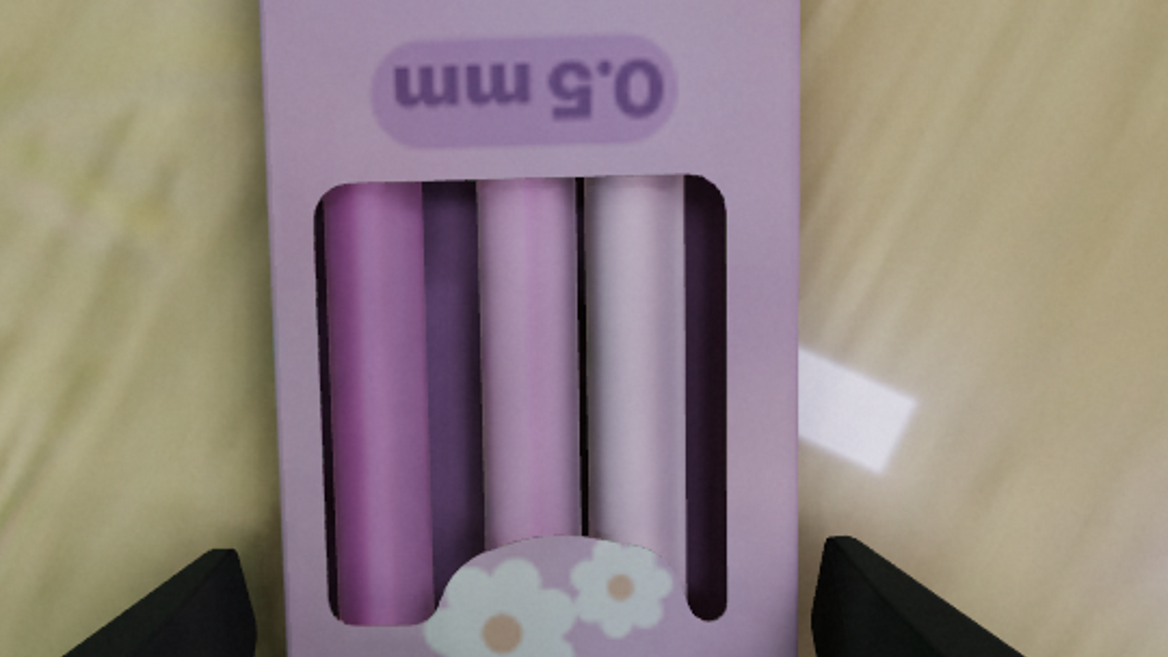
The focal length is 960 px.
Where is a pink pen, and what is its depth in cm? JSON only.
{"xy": [531, 336], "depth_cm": 10.5}
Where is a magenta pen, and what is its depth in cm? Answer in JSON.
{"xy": [390, 271], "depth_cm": 10.5}
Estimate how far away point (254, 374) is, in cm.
12.2
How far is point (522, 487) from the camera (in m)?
0.106
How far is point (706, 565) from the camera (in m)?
0.121
